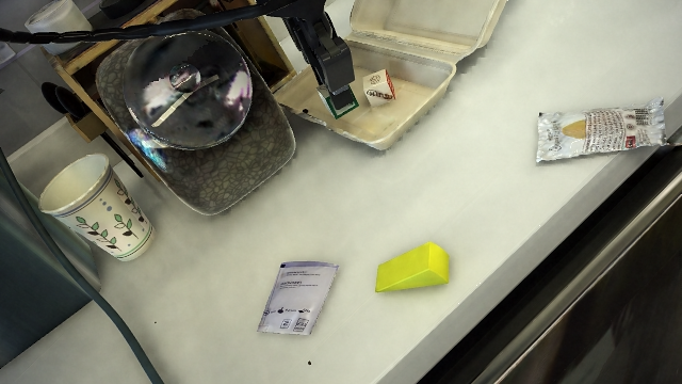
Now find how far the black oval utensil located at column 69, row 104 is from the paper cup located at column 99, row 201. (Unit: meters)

0.158 meters

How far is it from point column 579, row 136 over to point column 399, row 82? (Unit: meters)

0.258 meters

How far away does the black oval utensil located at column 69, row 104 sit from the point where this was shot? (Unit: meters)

0.689 meters

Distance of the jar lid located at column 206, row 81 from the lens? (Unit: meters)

0.563 meters

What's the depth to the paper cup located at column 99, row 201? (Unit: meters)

0.613 meters

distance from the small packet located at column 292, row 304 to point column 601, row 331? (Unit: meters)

0.297 meters

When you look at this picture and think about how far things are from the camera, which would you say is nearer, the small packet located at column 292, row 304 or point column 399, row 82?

the small packet located at column 292, row 304

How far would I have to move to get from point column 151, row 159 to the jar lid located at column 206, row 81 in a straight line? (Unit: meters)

0.102 meters

